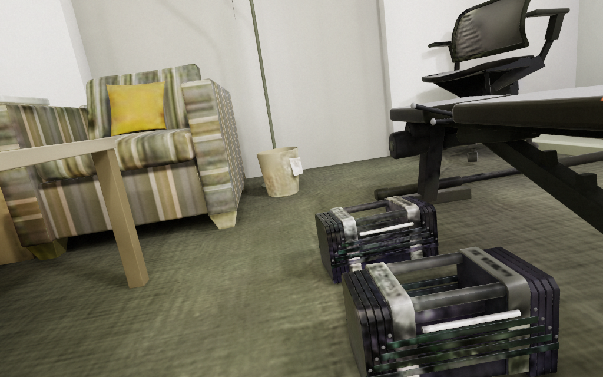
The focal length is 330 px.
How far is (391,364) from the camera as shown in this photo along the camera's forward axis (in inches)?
18.53

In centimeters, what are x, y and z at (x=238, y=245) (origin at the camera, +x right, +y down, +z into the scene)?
(-22.9, 20.8, 119.7)

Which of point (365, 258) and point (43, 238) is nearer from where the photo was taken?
point (365, 258)

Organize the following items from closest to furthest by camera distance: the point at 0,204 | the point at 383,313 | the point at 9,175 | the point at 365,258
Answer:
the point at 383,313 < the point at 365,258 < the point at 9,175 < the point at 0,204

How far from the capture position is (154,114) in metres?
1.591

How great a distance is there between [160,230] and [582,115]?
59.92 inches

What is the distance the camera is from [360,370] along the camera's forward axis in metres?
0.531

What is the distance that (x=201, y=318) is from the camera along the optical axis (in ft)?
2.547

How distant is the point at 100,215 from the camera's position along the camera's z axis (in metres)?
1.325

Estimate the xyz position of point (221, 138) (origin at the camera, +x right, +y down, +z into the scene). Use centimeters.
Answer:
(-31.5, -19.7, 130.7)

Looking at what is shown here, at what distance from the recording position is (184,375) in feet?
1.989

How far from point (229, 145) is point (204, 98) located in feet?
0.868

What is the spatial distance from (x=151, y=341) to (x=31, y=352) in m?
0.283

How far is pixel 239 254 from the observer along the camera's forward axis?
112.1 cm

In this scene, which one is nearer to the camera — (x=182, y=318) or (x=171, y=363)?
(x=171, y=363)

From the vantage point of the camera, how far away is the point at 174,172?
52.14 inches

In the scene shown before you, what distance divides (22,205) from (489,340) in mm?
1551
